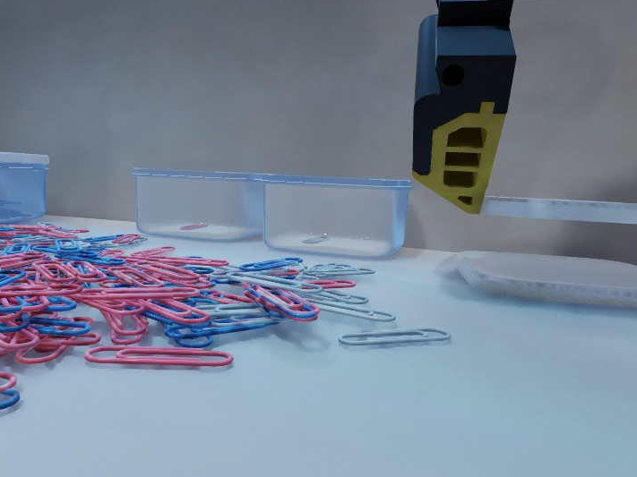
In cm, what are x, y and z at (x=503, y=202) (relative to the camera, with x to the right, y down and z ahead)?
(6.1, -1.2, 17.4)

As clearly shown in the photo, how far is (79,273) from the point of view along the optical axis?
151mm

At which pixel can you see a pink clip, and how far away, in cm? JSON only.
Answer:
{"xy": [134, 360], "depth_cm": 10.3}

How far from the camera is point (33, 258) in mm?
169

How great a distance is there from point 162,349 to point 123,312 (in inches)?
0.57

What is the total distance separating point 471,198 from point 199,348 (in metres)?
0.123

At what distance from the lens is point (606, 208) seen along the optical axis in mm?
163

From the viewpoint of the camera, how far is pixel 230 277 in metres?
0.145

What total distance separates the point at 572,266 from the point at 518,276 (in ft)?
0.157

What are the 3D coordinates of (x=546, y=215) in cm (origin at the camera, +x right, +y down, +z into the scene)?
(7.2, -0.7, 16.7)

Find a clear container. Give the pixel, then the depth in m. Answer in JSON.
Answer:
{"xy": [354, 206], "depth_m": 0.252}

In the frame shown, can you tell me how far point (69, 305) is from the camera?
10.7cm

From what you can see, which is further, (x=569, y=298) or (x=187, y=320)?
(x=569, y=298)

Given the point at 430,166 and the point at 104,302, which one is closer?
the point at 104,302

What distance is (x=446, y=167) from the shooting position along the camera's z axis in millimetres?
174

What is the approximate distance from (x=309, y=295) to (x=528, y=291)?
7.9 cm

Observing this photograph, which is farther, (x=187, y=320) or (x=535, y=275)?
(x=535, y=275)

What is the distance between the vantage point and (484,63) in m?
0.138

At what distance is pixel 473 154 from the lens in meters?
0.177
